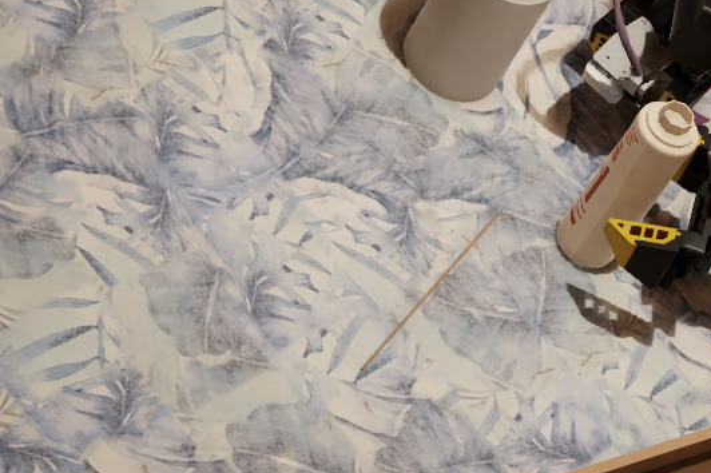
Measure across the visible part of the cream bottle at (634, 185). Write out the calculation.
Real span ≈ 5.7 cm
Edges: (602, 163), (656, 201)
Apparent span = √((656 - 602)² + (201 - 163)²) = 66 px
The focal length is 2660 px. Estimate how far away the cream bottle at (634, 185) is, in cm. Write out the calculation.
Distance from the camera = focal length · real span / apparent span = 2660 · 5.7 / 66 = 229.7 cm
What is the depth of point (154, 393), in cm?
213.8
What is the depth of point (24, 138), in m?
2.246
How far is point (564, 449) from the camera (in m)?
2.257
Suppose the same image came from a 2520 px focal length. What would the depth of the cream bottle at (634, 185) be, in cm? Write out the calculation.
Distance from the camera = focal length · real span / apparent span = 2520 · 5.7 / 66 = 217.6 cm
